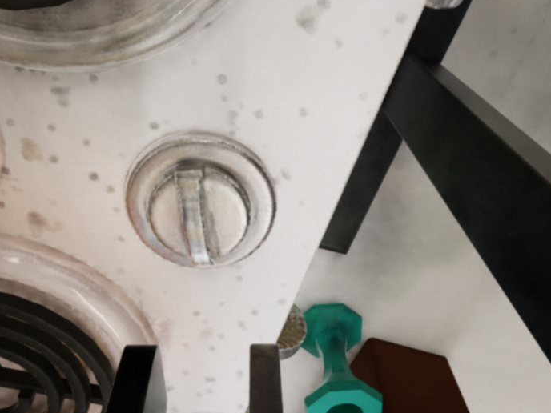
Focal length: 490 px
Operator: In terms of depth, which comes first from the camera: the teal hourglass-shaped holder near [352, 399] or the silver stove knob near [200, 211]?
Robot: silver stove knob
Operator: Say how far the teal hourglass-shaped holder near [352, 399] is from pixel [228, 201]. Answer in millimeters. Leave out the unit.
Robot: 734
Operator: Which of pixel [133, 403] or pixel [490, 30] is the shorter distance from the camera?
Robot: pixel [133, 403]
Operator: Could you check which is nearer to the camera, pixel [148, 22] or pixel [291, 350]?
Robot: pixel [148, 22]
